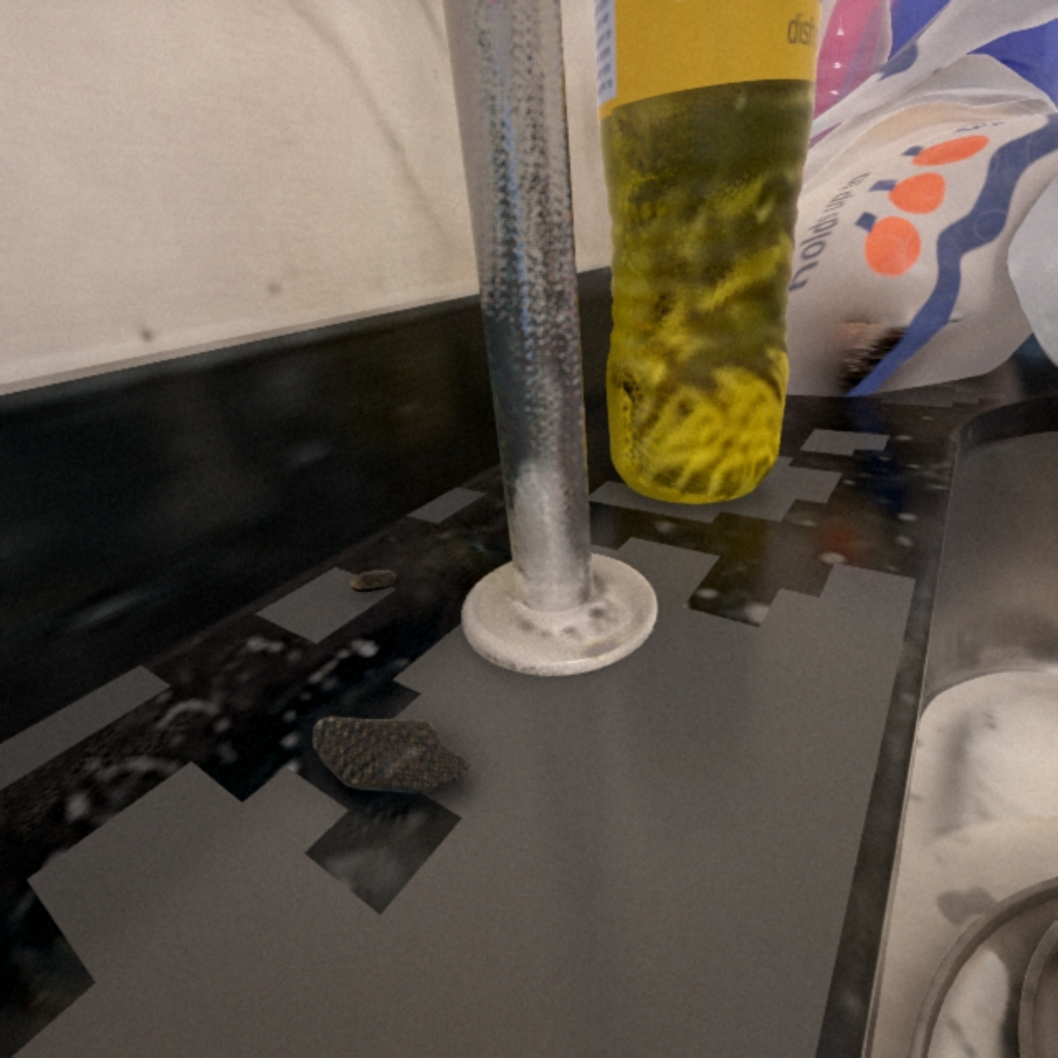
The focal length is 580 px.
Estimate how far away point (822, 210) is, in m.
0.283
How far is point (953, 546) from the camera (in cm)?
29.8
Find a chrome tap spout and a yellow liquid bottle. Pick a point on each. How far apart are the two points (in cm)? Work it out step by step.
Chrome tap spout: at (544, 410), depth: about 12.3 cm
Yellow liquid bottle: at (668, 73), depth: about 15.4 cm
Gap in the image plane: about 10.1 cm
Depth gap = 15.4 - 12.3 = 3.1 cm
Distance = sqrt(gap in the image plane^2 + depth gap^2) = sqrt(10.1^2 + 3.1^2) = 10.6 cm
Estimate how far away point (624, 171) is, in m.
0.173
